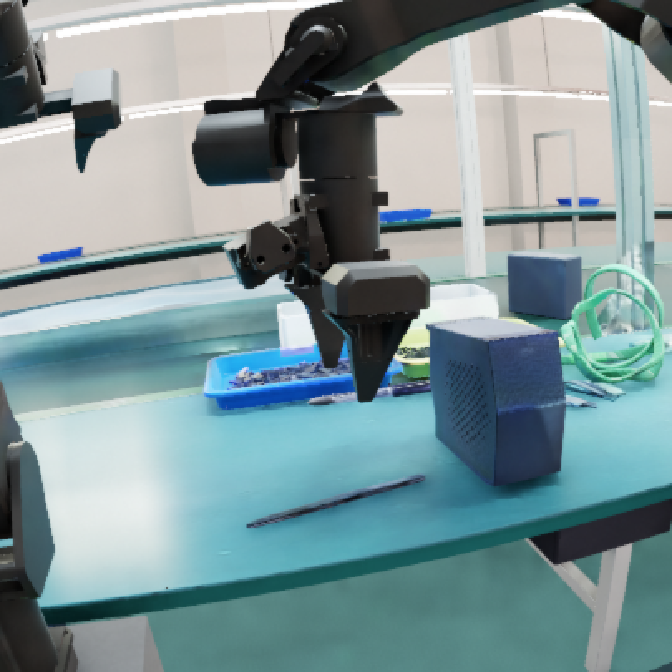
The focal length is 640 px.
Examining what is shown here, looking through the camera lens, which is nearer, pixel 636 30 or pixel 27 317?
pixel 636 30

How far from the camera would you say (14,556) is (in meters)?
0.240

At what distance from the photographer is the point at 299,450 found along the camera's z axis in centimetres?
59.4

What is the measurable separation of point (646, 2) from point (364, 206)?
0.781 feet

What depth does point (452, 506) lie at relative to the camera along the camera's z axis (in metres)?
0.462

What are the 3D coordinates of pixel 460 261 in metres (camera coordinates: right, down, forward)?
(0.369, -0.226, 1.873)

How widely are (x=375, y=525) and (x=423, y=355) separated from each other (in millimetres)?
427

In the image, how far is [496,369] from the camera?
18.09 inches

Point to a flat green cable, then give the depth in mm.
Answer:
[654,369], 692 mm

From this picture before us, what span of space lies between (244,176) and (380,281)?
0.146m

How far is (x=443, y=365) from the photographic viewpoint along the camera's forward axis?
1.808ft

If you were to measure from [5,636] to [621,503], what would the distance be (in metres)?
0.439

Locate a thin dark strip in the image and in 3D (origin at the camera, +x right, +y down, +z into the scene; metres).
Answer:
[271, 520], at (-0.048, 0.137, 0.459)

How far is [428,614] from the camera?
1.374m

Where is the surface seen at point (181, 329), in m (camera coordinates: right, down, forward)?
(-0.273, -0.014, 1.109)

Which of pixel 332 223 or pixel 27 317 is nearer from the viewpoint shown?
pixel 332 223

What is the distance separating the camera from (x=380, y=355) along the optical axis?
43.3 cm

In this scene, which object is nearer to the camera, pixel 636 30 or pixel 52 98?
pixel 636 30

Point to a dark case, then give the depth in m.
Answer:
(493, 415), 0.464 m

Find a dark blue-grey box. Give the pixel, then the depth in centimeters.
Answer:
(553,274), 104.2 centimeters

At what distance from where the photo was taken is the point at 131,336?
1.100m
